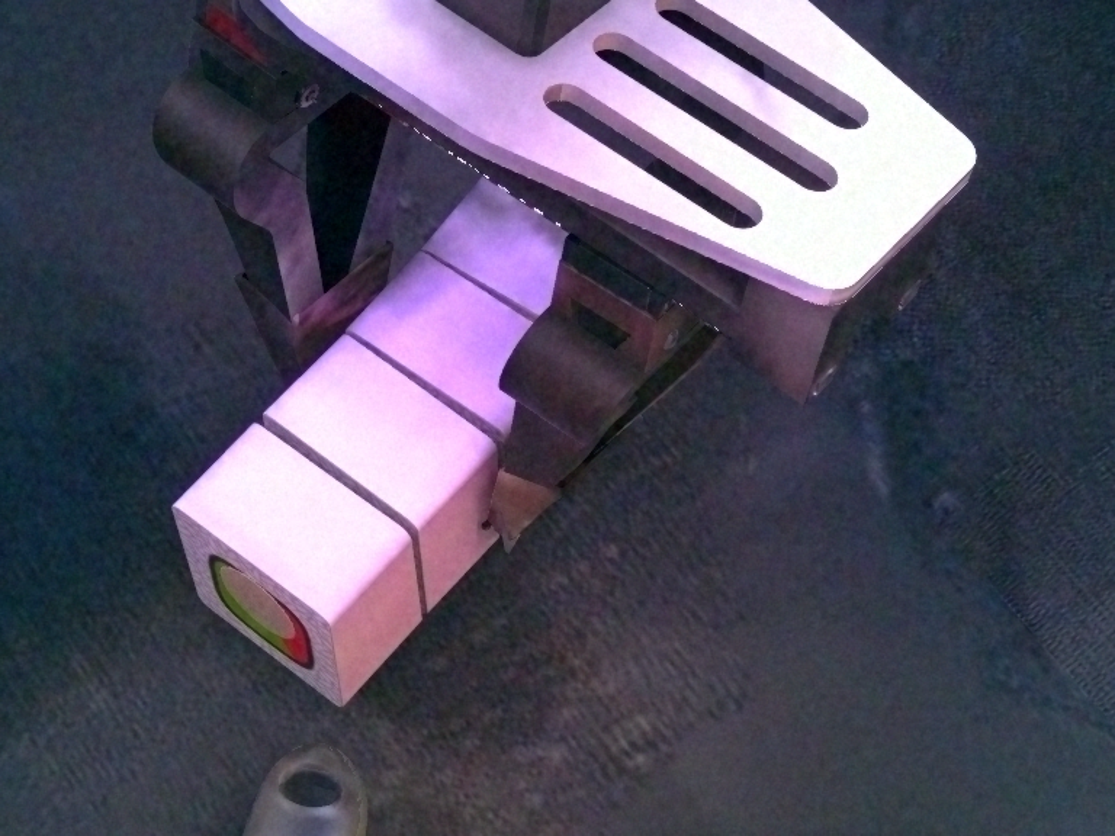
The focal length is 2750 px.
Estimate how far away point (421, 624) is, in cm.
54.4
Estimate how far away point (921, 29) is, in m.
0.607
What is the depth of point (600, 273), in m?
0.428
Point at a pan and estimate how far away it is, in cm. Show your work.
Location: (331, 768)
Opposite edges: (258, 789), (364, 789)
Size in pixels = 364 - 258 = 106 px
True size ~ 1.9 cm
Distance from the camera = focal length * true size / size in pixels = 2750 * 1.9 / 106 = 49.3 cm
